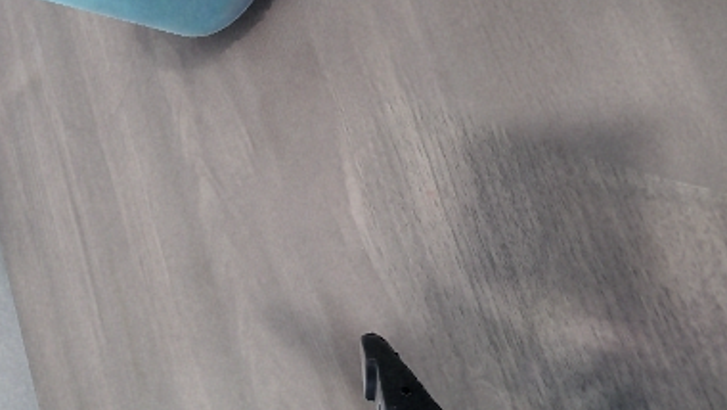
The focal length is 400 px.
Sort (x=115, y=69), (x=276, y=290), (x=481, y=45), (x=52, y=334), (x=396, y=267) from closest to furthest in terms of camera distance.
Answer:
(x=481, y=45) → (x=396, y=267) → (x=276, y=290) → (x=115, y=69) → (x=52, y=334)

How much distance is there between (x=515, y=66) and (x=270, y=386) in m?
0.172

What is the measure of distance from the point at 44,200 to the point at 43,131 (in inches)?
2.14

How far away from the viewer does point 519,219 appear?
0.129 metres

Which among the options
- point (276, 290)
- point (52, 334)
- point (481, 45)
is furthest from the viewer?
point (52, 334)

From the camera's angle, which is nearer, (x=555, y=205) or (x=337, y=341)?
(x=555, y=205)

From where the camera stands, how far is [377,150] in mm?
150

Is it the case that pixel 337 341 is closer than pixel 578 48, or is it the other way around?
pixel 578 48

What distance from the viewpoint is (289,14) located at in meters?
0.163

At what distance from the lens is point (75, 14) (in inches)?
9.75

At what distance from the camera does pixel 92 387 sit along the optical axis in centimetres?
29.1

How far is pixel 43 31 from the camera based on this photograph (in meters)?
0.273

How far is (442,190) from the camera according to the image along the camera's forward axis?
140 millimetres

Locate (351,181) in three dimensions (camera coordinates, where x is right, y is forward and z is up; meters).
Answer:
(-0.006, 0.158, 0.009)

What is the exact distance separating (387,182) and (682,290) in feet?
0.287

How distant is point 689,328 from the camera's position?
0.370 feet

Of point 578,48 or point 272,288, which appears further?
point 272,288

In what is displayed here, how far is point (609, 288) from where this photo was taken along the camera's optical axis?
0.395 ft

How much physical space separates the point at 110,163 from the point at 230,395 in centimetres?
16.0

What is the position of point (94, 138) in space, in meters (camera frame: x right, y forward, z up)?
(-0.179, 0.252, 0.044)

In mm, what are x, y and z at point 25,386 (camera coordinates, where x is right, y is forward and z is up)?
(-319, 363, -170)

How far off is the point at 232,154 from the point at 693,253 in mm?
170
